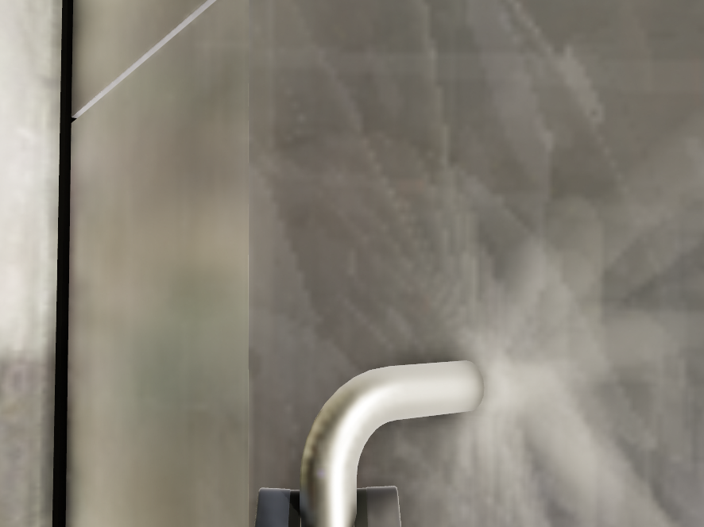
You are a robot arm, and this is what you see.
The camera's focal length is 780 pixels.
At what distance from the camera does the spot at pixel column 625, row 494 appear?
The depth is 9.9 centimetres.
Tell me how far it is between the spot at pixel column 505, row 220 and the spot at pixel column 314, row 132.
Around 6.2 centimetres.
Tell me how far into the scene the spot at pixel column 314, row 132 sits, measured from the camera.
Depth: 16.7 centimetres.
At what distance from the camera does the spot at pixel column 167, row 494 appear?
That's 50.7 centimetres.
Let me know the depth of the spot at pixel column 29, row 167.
It's 74.3 centimetres away.
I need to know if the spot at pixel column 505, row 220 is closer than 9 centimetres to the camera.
No.
